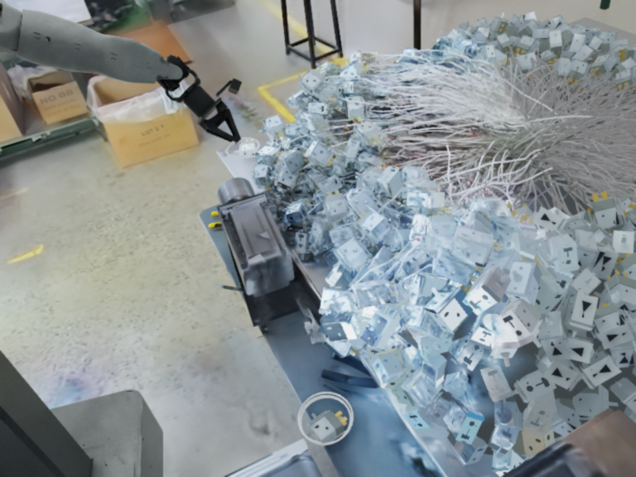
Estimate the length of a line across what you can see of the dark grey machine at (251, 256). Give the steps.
Real span: about 28.2 cm
Endpoints: (240, 177), (261, 324)
Span in pixels = sqrt((261 - 240)^2 + (324 - 177)^2) = 148 px
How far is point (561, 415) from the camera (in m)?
0.624
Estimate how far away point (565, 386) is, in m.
0.578
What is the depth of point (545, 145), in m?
1.060
